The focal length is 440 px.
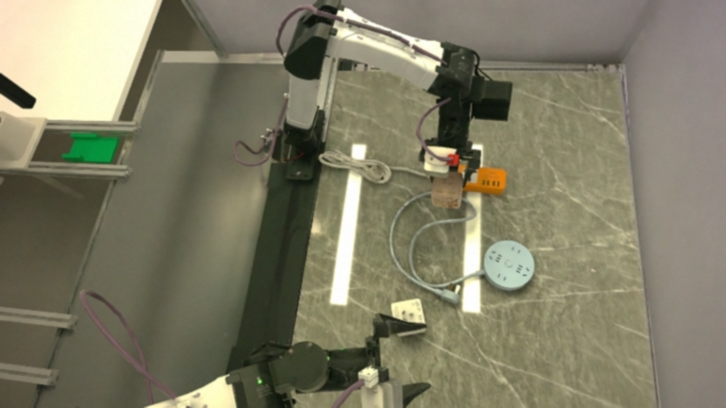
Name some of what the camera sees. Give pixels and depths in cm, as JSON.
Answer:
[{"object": "light blue round power socket", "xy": [503, 262], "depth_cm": 91.5}]

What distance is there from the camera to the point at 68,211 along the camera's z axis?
6.809ft

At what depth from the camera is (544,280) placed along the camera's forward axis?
3.010 ft

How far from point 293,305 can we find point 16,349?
5.288ft

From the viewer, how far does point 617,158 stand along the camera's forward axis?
995 millimetres

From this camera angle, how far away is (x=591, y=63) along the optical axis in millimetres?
1140

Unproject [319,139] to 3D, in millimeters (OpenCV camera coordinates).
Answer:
(-109, -161, 1102)

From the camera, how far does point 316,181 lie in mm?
1076

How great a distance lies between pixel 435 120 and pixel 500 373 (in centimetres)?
59.5

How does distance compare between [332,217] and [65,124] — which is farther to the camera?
[65,124]

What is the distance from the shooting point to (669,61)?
86.7 cm

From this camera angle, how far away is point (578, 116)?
104.8 cm

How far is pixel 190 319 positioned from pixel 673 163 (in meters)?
1.033

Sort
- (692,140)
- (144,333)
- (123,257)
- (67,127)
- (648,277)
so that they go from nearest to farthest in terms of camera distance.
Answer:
(692,140), (648,277), (144,333), (123,257), (67,127)

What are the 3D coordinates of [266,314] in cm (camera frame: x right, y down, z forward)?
(-21.2, 24.1, 96.9)

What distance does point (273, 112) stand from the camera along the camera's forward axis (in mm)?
1171

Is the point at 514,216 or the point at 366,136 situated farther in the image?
the point at 366,136

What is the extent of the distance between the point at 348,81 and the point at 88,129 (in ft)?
2.371
